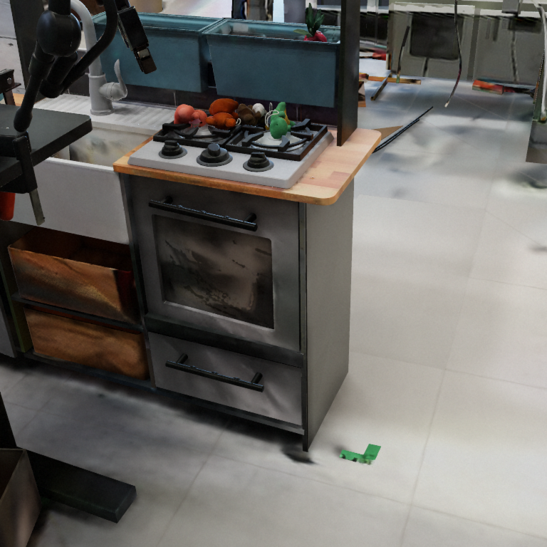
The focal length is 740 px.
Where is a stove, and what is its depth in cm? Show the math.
Pixel: (217, 161)
Edge pixels: (129, 156), (321, 153)
Apparent span = √((321 - 129)² + (156 - 153)²) = 192 px
Actual span ≈ 32.4 cm
Distance from the camera = focal length × actual span / apparent span = 740 × 32.4 / 192 = 124.9 cm
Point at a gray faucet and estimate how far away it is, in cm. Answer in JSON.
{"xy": [101, 101], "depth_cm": 145.0}
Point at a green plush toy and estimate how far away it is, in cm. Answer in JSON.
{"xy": [278, 114], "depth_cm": 126.9}
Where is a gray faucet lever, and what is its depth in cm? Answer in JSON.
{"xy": [115, 90], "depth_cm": 142.6}
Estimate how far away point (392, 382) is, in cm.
162.6
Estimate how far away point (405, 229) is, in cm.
220.1
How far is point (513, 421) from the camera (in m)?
1.513
